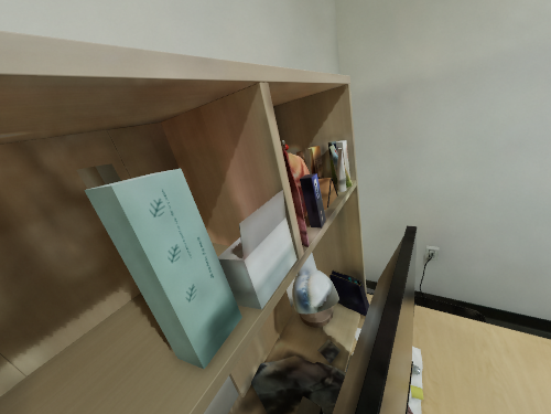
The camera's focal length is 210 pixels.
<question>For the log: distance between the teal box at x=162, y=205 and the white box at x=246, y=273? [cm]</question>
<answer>12.1</answer>
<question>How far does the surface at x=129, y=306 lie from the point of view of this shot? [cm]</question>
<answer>33.2</answer>
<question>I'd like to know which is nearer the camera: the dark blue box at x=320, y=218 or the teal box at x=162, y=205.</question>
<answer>teal box</answer>
